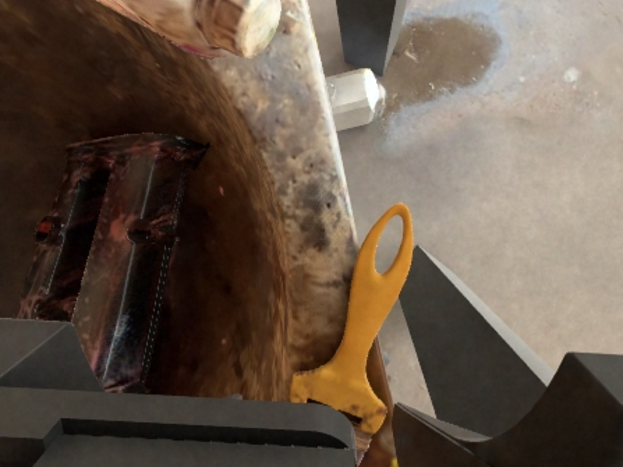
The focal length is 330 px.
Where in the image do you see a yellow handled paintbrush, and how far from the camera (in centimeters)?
[339,386], 27.3 centimeters

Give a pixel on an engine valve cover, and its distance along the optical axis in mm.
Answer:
(133,225), 413 mm

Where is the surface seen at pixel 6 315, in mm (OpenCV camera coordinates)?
(-450, 107, 573)

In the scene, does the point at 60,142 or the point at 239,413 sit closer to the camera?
the point at 239,413

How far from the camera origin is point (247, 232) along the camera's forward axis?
0.49 meters

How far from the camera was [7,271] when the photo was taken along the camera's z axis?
0.58 m

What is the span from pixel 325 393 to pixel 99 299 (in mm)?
274

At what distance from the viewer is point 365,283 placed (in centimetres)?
25.4

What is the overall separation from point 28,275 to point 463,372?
0.58 meters

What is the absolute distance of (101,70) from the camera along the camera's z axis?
1.384 ft

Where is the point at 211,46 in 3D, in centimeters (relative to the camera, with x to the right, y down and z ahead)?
(-6.2, -12.1, 19.7)

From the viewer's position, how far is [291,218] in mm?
268

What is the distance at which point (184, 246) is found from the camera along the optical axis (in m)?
0.61

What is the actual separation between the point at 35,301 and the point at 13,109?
26.9cm

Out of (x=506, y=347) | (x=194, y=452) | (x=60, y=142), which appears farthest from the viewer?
(x=60, y=142)

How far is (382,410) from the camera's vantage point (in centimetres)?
27.1

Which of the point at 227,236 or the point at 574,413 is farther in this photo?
the point at 227,236

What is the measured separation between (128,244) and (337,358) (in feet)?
0.92

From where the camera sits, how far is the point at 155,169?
42.4 cm
